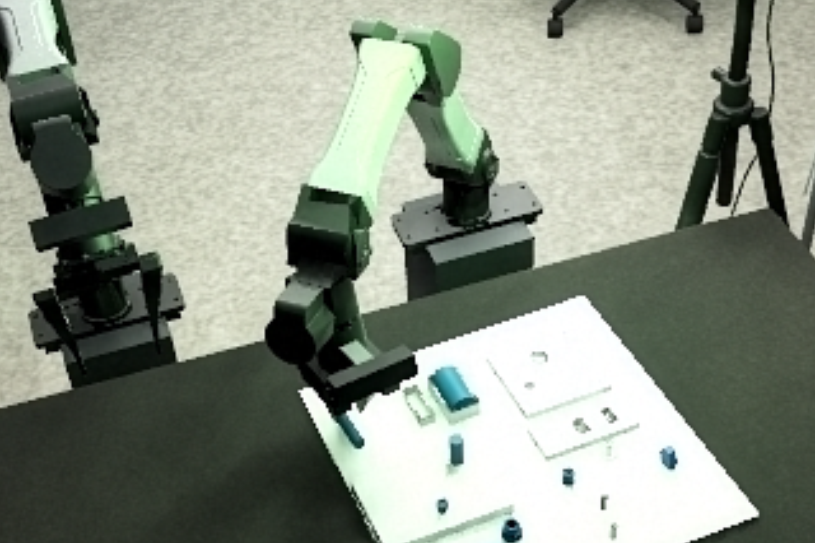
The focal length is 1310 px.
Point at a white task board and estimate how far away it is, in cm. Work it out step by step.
Position in the image: (543, 421)
Edge pixels: (364, 517), (669, 401)
Size in pixels = √((669 − 364)² + (517 − 401)²) = 326 px
True size ≈ 38.6 cm
Distance = focal length × true size ÷ size in pixels = 1310 × 38.6 ÷ 326 = 155.1 cm
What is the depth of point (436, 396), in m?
1.540
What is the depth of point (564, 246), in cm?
303.0
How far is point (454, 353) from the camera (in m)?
1.605
